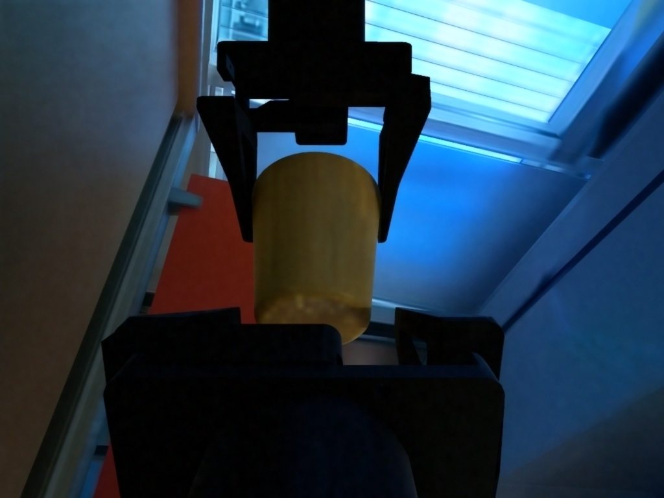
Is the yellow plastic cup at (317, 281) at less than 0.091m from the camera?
No
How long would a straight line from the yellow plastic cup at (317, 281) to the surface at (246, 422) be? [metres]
0.09
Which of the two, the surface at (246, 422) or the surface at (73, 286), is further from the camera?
surface at (73, 286)
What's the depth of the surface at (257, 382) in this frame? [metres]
0.11
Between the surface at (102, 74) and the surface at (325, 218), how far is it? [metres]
0.54
